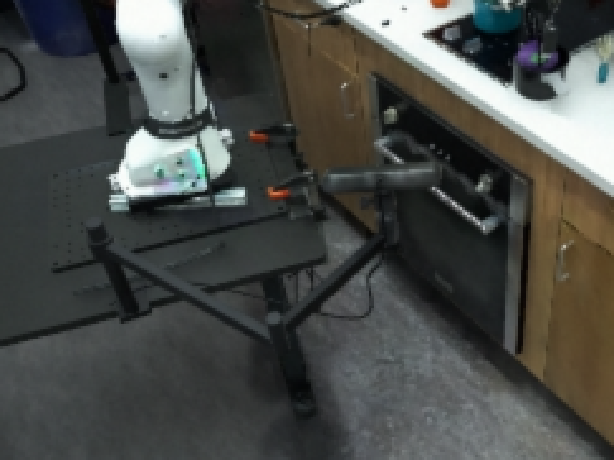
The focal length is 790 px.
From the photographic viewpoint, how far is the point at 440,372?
2224mm

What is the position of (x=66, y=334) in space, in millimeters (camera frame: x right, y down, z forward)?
(-721, 326, 2557)

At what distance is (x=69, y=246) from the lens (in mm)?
1609

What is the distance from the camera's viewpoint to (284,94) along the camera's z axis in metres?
2.652

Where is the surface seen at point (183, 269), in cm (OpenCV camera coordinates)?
(-22.4, 7.5, 153.5)

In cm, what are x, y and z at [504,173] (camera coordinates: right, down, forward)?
(43.5, -12.4, 170.0)

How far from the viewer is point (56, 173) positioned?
1791 mm

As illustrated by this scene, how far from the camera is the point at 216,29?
9.490 ft

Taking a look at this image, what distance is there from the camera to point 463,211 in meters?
1.842

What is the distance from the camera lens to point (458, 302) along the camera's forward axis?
2175mm

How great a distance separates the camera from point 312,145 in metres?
2.660

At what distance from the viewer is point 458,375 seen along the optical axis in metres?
2.207
